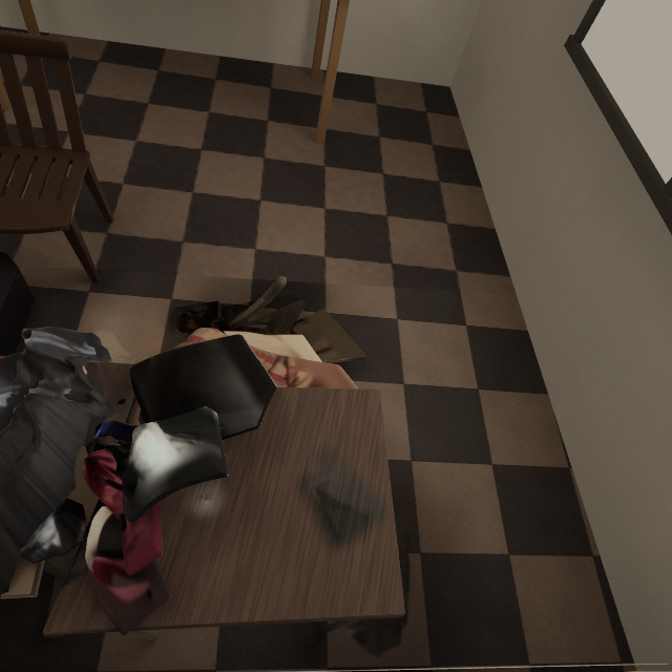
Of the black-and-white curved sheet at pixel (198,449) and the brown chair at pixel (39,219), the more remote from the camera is the brown chair.
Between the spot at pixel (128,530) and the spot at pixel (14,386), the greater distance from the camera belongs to the spot at pixel (14,386).
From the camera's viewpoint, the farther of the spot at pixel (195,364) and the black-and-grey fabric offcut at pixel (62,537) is the spot at pixel (195,364).
